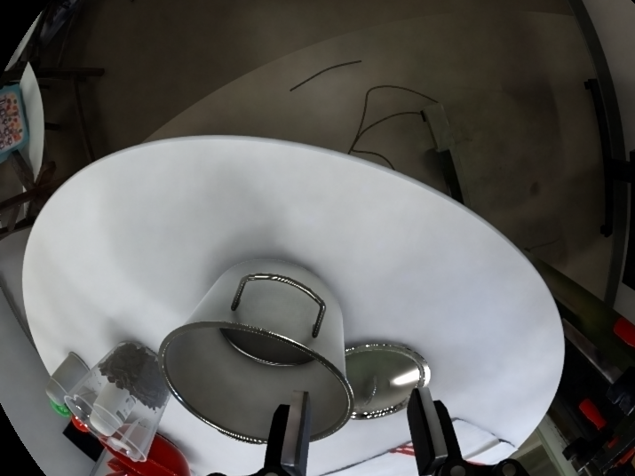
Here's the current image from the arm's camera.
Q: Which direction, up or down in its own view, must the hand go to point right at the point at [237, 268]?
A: Up
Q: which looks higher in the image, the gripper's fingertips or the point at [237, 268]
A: The point at [237, 268]
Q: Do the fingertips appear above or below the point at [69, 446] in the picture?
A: Above
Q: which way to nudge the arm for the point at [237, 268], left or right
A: Left
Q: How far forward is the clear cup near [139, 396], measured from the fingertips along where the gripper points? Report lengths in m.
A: Approx. 0.009 metres
